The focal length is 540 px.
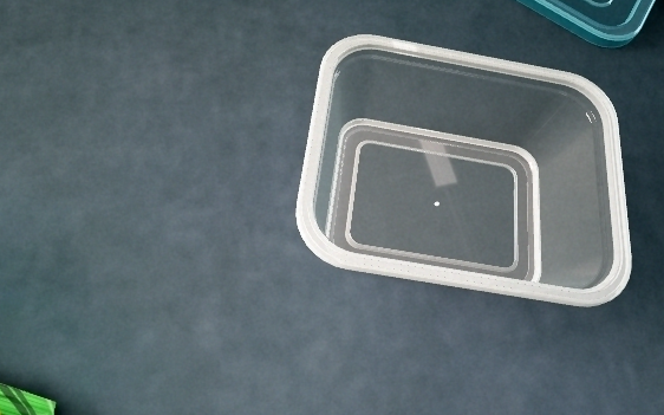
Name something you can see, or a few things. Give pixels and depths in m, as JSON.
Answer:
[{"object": "clear plastic container", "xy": [421, 162], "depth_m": 0.294}]

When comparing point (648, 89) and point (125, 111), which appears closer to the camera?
point (125, 111)

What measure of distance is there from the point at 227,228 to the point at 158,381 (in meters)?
0.08

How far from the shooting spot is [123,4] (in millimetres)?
313

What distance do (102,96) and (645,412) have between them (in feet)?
1.05

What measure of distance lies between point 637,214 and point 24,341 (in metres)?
0.32

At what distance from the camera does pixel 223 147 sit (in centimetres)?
28.7

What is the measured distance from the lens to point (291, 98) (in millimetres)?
303

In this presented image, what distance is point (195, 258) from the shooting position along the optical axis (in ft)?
0.86

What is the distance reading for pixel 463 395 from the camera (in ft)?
0.83

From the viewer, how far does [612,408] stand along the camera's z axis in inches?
10.22

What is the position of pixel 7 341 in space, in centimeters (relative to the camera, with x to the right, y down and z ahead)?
(-14.2, 5.8, 24.0)

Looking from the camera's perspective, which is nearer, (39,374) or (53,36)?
(39,374)

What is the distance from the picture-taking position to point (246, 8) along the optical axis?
322 millimetres

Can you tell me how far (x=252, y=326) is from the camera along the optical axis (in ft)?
0.83

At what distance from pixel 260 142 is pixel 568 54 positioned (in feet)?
0.68

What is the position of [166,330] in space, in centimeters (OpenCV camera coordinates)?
(-7.6, 5.6, 24.9)

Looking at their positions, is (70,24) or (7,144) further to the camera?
(70,24)
